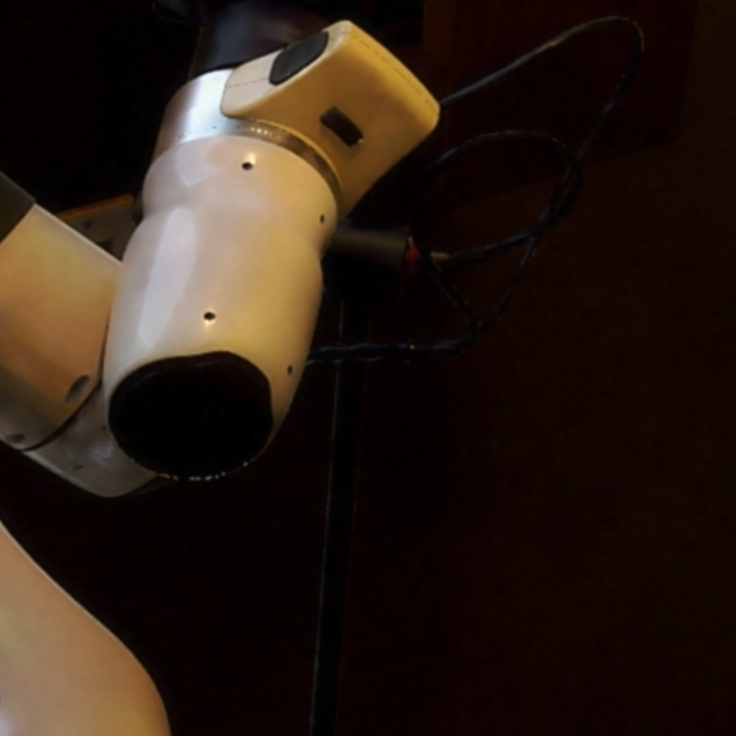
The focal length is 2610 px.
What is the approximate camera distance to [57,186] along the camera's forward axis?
1639mm

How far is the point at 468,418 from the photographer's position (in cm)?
197.1

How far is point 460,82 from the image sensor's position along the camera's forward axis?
5.768 ft

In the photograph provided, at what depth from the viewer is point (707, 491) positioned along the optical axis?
2.180 metres

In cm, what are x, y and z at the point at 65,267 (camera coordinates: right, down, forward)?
(-13.1, -4.4, 113.0)

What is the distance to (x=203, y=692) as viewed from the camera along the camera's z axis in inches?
78.16

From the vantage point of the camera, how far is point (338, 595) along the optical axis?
1.546 metres

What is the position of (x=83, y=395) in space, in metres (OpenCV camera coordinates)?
(-0.124, 0.012, 1.134)

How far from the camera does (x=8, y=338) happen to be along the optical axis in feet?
3.656

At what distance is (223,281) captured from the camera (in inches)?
42.39

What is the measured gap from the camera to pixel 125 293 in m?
1.094

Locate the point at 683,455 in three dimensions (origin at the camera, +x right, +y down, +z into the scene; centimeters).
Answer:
(25.6, 7.1, 213.6)

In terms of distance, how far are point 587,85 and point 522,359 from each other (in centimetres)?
24.1

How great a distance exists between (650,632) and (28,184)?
2.767ft
